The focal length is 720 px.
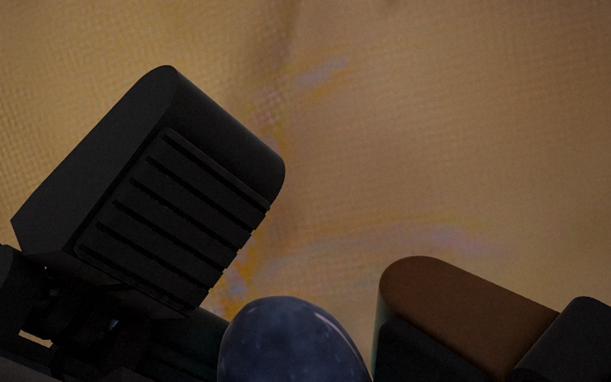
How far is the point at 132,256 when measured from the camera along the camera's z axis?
9.3 centimetres

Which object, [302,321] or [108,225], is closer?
[108,225]

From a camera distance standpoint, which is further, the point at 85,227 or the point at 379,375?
the point at 379,375

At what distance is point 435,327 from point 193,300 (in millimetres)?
40

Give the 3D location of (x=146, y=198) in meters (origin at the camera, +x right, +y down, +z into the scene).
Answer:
(-0.020, 0.001, 0.092)

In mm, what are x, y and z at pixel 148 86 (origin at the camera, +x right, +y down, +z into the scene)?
(-22, -14, 98)

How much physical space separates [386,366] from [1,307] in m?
0.063

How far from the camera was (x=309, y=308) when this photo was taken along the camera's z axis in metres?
0.120

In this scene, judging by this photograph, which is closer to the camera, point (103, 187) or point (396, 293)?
point (103, 187)

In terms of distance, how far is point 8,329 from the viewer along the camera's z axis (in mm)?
94

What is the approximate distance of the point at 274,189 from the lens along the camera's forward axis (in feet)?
0.346

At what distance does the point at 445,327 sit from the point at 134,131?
0.058m

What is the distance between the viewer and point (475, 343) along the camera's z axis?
113 mm

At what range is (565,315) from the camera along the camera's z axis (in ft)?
0.366

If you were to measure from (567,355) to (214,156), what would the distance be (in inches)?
2.30

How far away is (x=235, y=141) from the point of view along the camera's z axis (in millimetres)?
100

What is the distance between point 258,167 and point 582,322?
55 millimetres

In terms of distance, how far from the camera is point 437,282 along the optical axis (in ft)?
0.404

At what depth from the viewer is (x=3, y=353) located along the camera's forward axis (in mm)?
92

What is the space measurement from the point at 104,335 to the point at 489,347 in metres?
0.059

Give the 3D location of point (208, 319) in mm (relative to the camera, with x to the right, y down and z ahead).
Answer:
(-18, 24, 134)
